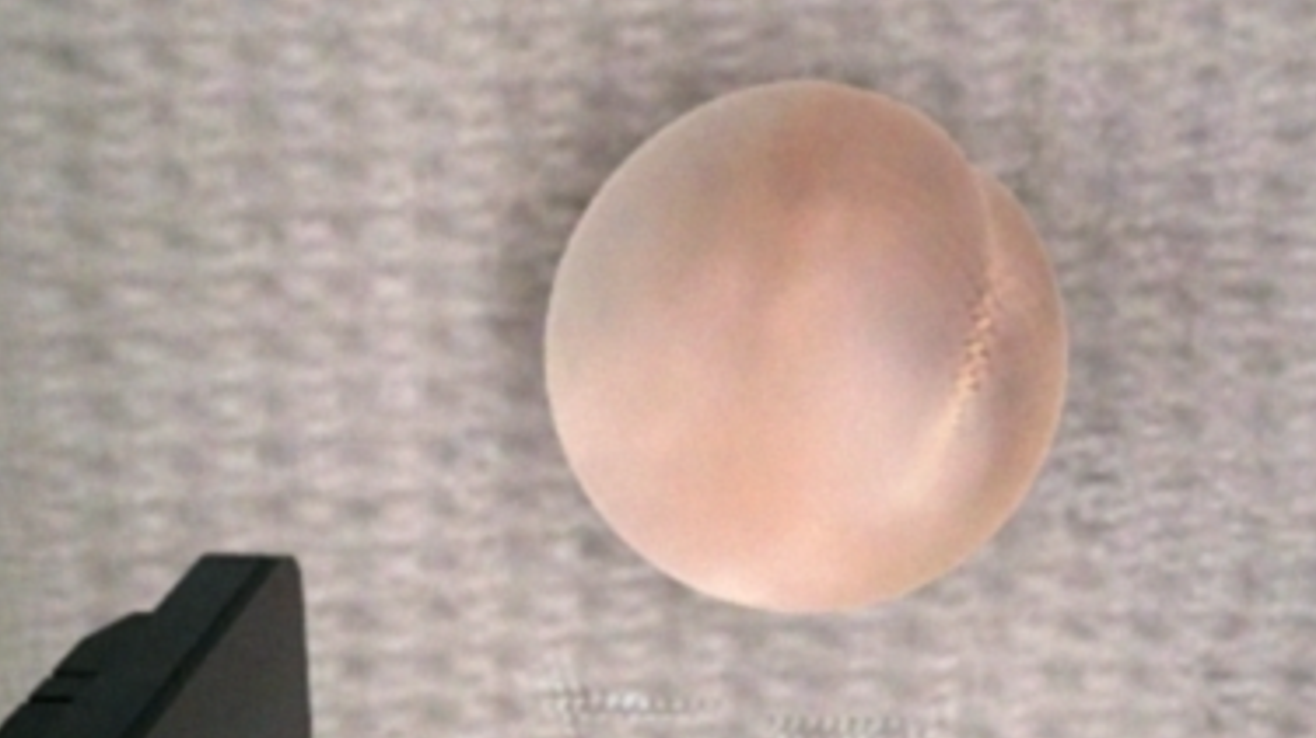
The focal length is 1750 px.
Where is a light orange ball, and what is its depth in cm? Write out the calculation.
Pixel: (778, 306)
Opposite edges: (618, 168), (988, 538)
Size in the image = sqrt((988 - 618)^2 + (538 - 168)^2) = 523 px
Physical size: about 5.9 cm
Distance = focal length * physical size / size in the image = 1750 * 5.9 / 523 = 19.7 cm
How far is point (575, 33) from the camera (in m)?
0.231
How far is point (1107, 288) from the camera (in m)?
0.241
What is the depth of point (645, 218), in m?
0.190
